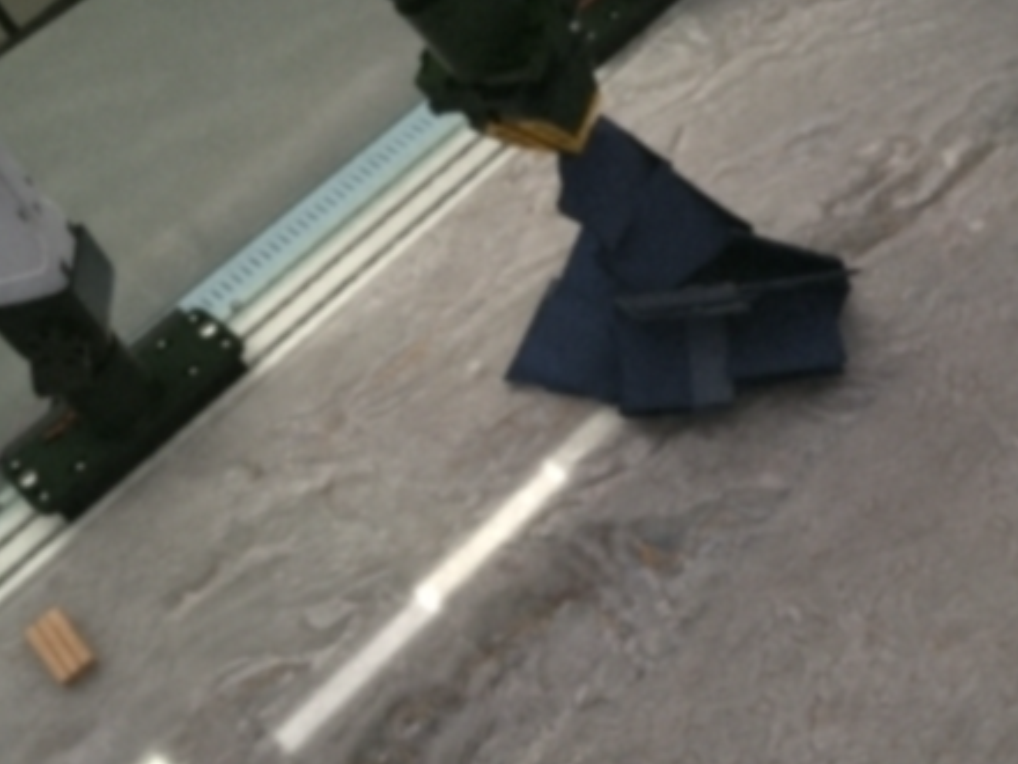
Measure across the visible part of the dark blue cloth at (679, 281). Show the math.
Actual span ≈ 20.8 cm
Opposite edges: (569, 255), (837, 320)
Span in pixels = √((837 - 569)² + (320 - 255)²) = 276 px
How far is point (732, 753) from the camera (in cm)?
52.1
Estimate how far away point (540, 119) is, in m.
0.54
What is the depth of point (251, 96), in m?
0.95
